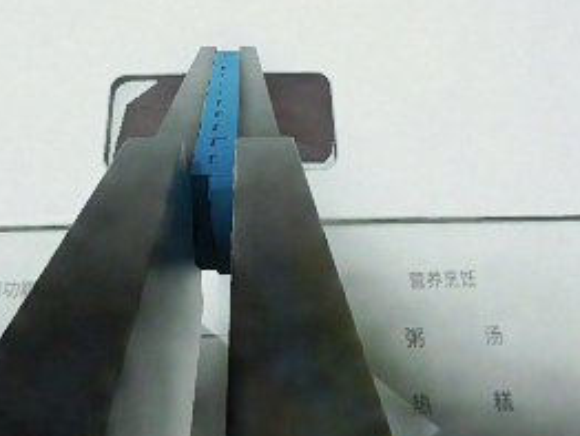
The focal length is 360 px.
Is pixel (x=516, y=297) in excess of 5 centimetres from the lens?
Yes
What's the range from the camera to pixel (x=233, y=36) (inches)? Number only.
3.3
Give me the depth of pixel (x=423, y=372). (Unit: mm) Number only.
90
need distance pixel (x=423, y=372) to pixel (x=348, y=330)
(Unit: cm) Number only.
7.8
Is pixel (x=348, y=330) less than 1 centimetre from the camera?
No
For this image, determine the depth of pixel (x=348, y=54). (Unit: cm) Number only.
8.9
